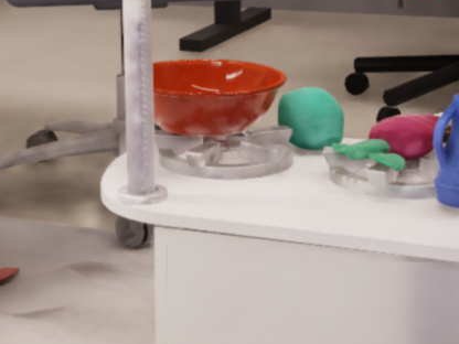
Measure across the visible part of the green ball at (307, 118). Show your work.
Real size ~ 6.7 cm
Edge pixels: (277, 118), (345, 118)
Apparent size = 345 - 277 = 68 px
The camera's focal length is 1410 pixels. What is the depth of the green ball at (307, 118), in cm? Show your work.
Depth = focal length * real size / apparent size = 1410 * 6.7 / 68 = 138.9 cm
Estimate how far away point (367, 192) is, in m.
1.250
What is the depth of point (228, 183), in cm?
129.6
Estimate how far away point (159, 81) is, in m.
1.450
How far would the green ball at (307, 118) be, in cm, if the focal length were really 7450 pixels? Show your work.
Depth = focal length * real size / apparent size = 7450 * 6.7 / 68 = 734.0 cm
